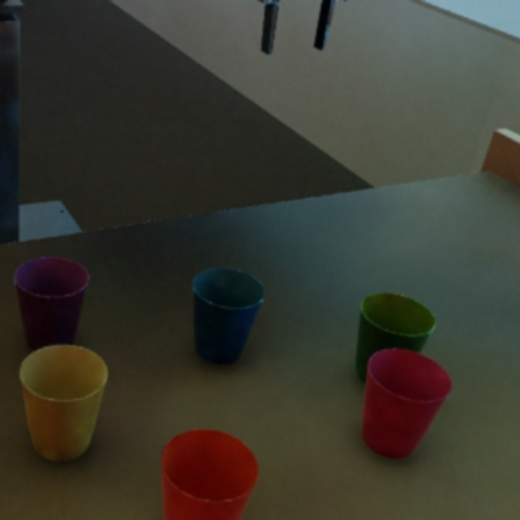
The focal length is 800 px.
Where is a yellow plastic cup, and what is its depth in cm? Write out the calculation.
Location: (51, 374)
Opposite edges: (42, 456), (70, 345)
Apparent size = √((70 - 42)² + (456 - 345)²) = 114 px
Physical size ≈ 10.2 cm
Depth = focal length · physical size / apparent size = 800 · 10.2 / 114 = 71.6 cm
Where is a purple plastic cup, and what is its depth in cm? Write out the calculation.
Location: (59, 314)
Opposite edges: (18, 307), (85, 296)
Apparent size = √((85 - 18)² + (307 - 296)²) = 68 px
Physical size ≈ 7.0 cm
Depth = focal length · physical size / apparent size = 800 · 7.0 / 68 = 82.4 cm
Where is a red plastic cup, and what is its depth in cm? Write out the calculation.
Location: (200, 477)
Opposite edges: (161, 474), (258, 474)
Apparent size = 258 - 161 = 97 px
Physical size ≈ 7.8 cm
Depth = focal length · physical size / apparent size = 800 · 7.8 / 97 = 64.3 cm
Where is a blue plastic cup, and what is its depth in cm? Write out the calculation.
Location: (218, 301)
Opposite edges: (228, 268), (228, 363)
Apparent size = 363 - 268 = 95 px
Physical size ≈ 10.4 cm
Depth = focal length · physical size / apparent size = 800 · 10.4 / 95 = 87.6 cm
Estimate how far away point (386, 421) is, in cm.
73.8
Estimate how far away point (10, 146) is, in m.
1.526
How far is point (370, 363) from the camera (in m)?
0.760
